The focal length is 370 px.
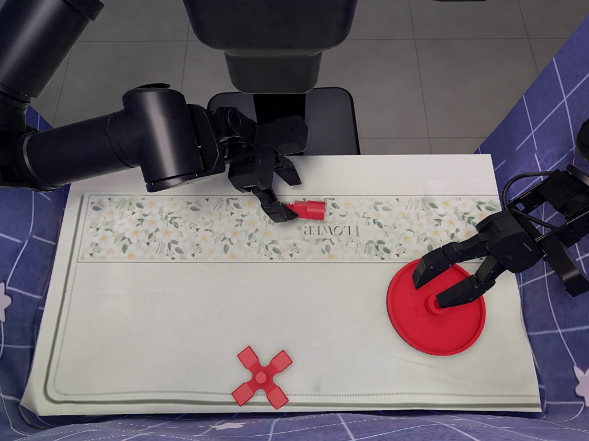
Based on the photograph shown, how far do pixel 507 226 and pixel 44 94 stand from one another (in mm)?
2131

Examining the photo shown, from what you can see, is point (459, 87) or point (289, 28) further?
point (459, 87)

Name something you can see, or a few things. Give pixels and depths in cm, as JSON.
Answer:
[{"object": "red threaded column", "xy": [314, 213], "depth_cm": 80.5}]

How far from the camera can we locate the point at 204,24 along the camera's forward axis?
551 millimetres

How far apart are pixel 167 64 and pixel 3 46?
1.575 meters

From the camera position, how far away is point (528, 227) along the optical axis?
0.539m

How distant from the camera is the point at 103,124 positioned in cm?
46.1

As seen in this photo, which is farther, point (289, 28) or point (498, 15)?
point (498, 15)

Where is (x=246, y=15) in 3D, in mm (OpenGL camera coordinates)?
(-69, 294, -532)

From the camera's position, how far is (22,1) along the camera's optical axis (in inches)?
18.36

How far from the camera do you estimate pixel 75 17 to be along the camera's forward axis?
49.6 centimetres

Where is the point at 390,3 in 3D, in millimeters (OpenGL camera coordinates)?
(527, 1198, -2047)

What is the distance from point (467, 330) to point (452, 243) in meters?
0.275

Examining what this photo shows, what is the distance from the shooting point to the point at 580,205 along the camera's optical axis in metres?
0.497

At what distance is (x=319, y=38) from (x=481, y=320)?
2.019 ft

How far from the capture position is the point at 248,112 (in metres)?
1.438

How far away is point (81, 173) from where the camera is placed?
487 mm

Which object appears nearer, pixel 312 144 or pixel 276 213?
pixel 276 213
